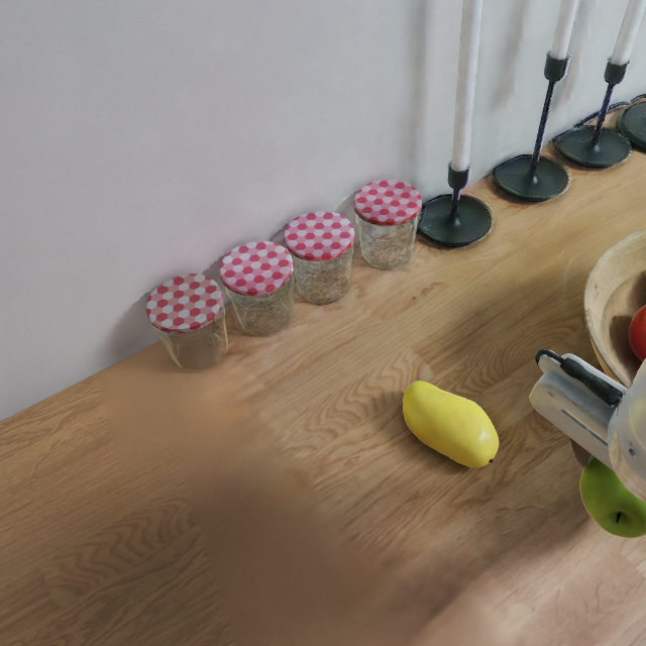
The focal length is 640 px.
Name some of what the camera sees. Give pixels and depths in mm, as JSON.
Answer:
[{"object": "white candle", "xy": [627, 44], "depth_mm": 901}, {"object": "black candle holder", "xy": [595, 153], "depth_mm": 1018}, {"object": "yellow mango", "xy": [452, 433], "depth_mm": 658}, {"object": "clear jar", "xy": [391, 241], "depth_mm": 841}]

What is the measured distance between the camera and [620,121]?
1059mm

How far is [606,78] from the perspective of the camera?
945 mm

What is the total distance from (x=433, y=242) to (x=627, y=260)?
26.5cm

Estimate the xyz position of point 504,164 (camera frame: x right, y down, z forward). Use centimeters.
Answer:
(28.7, -25.2, 101.8)

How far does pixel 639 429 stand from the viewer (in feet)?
1.108

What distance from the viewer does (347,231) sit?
0.803 m

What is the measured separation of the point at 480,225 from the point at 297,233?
28.7cm

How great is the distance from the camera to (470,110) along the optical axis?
0.799 m

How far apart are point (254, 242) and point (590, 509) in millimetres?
477

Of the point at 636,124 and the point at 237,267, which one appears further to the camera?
the point at 636,124

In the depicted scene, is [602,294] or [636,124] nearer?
[602,294]

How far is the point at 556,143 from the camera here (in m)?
1.045

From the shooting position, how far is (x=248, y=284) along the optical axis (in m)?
0.753

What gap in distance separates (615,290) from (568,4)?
36.1 cm

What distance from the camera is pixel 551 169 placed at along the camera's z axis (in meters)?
1.000

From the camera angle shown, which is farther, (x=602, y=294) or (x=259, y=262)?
(x=259, y=262)

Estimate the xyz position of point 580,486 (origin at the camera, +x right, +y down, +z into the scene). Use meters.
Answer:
(0.235, 0.148, 0.584)
